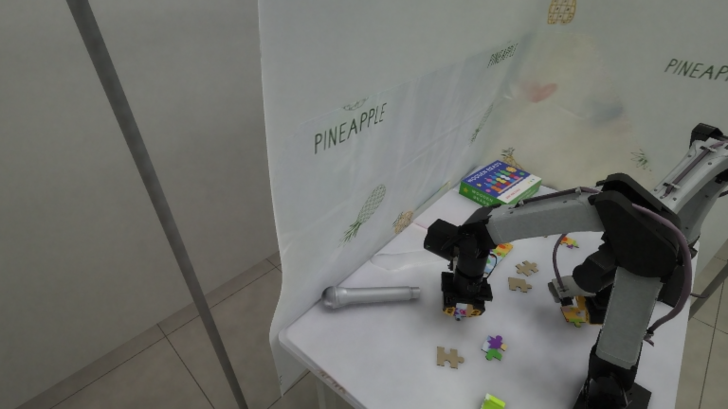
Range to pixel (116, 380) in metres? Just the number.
1.47
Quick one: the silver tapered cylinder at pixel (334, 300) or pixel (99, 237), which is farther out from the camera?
pixel (99, 237)
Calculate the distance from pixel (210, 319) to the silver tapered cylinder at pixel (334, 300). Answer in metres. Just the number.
0.27
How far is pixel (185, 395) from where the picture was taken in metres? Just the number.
1.42
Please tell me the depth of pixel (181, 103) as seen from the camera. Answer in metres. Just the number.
1.36
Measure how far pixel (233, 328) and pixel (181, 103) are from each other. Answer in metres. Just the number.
1.01
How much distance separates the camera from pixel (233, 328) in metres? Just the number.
1.66
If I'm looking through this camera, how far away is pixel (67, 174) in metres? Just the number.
1.19
